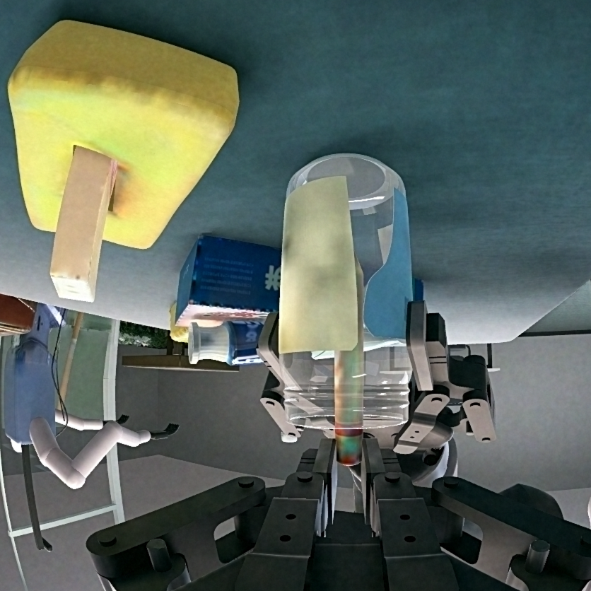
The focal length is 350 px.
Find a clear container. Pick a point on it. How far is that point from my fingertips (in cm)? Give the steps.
Where the fingertips would meet: at (349, 464), depth ≈ 14.3 cm
Clear container: at (370, 266), depth ≈ 12.6 cm
Forward = object depth - fingertip depth = 12.6 - 14.3 = -1.7 cm
Right of the fingertips ≈ 0.8 cm
Down from the fingertips ≈ -8.1 cm
Total distance = √(forward² + right² + down²) = √((-1.7)² + 0.8² + (-8.1)²) = 8.3 cm
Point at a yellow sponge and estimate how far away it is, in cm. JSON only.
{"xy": [124, 75], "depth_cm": 6.0}
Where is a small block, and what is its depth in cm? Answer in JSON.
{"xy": [72, 256], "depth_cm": 8.9}
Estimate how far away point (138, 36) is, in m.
0.063
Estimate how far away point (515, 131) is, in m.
0.115
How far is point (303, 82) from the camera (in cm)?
9.7
